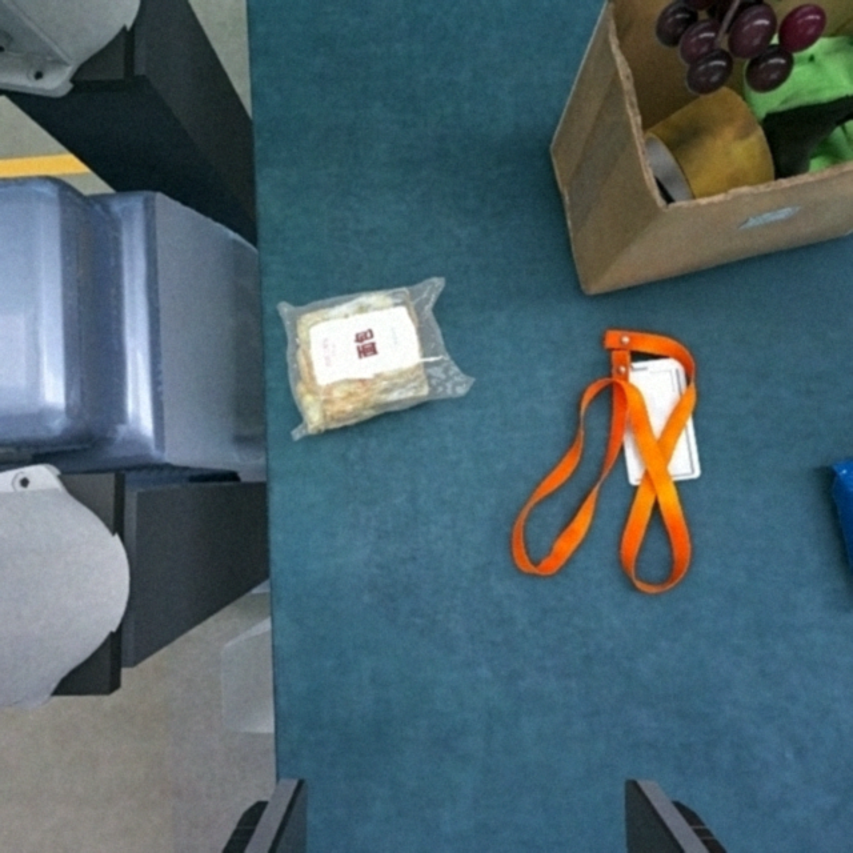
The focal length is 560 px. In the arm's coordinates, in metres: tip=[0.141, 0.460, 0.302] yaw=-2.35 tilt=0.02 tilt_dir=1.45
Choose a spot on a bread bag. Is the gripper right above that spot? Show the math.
Bread bag: pixel (409, 357)
Spot straight below the gripper: (446, 585)
Offset right in the picture ≈ -0.025 m
Offset up in the picture ≈ 0.172 m
Picture right, in the arm's axes = (cos(yaw), sin(yaw)) = (cos(-2.35), sin(-2.35)) = (-0.703, -0.711)
Picture up, in the arm's axes = (-sin(yaw), cos(yaw)) = (0.711, -0.703)
Move = offset right · picture right + offset up · picture up = -0.025 · (-0.703, -0.711) + 0.172 · (0.711, -0.703) = (0.140, -0.103) m
Goal = tip + move = (0.141, 0.460) + (0.140, -0.103) = (0.281, 0.357) m
Length of the move = √(0.140² + (-0.103)²) = 0.174 m
Lined up (within 0.02 m)? 0.174 ≥ 0.02, so no
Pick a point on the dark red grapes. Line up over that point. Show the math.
Dark red grapes: pixel (696, 37)
Spot straight below the gripper: (446, 585)
Offset right in the picture ≈ 0.114 m
Offset up in the picture ≈ 0.289 m
Picture right, in the arm's axes = (cos(yaw), sin(yaw)) = (cos(-2.35), sin(-2.35)) = (-0.703, -0.711)
Picture up, in the arm's axes = (-sin(yaw), cos(yaw)) = (0.711, -0.703)
Move = offset right · picture right + offset up · picture up = 0.114 · (-0.703, -0.711) + 0.289 · (0.711, -0.703) = (0.125, -0.284) m
Goal = tip + move = (0.141, 0.460) + (0.125, -0.284) = (0.266, 0.176) m
Length of the move = √(0.125² + (-0.284)²) = 0.310 m
Already lined up (within 0.02 m)? 0.310 ≥ 0.02, so no
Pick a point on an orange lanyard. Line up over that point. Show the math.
Orange lanyard: pixel (652, 460)
Spot straight below the gripper: (446, 585)
Offset right in the picture ≈ 0.163 m
Offset up in the picture ≈ 0.098 m
Picture right, in the arm's axes = (cos(yaw), sin(yaw)) = (cos(-2.35), sin(-2.35)) = (-0.703, -0.711)
Picture up, in the arm's axes = (-sin(yaw), cos(yaw)) = (0.711, -0.703)
Move = offset right · picture right + offset up · picture up = 0.163 · (-0.703, -0.711) + 0.098 · (0.711, -0.703) = (-0.045, -0.185) m
Goal = tip + move = (0.141, 0.460) + (-0.045, -0.185) = (0.096, 0.275) m
Length of the move = √((-0.045)² + (-0.185)²) = 0.190 m
Already lined up (within 0.02 m)? 0.190 ≥ 0.02, so no
